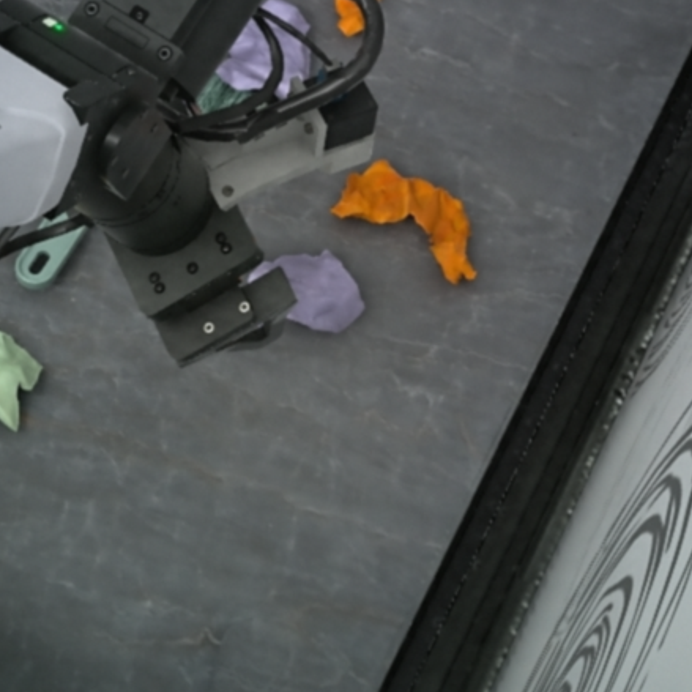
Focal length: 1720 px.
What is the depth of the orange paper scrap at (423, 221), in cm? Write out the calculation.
Physical size ≈ 8.3 cm
Edge pixels: (348, 178), (465, 245)
Apparent size = √((465 − 348)² + (245 − 178)²) = 135 px
Distance from the camera = focal length × physical size ÷ apparent size = 1720 × 8.3 ÷ 135 = 105.7 cm
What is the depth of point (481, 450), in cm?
99.0
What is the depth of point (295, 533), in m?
0.951
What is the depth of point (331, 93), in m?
0.809
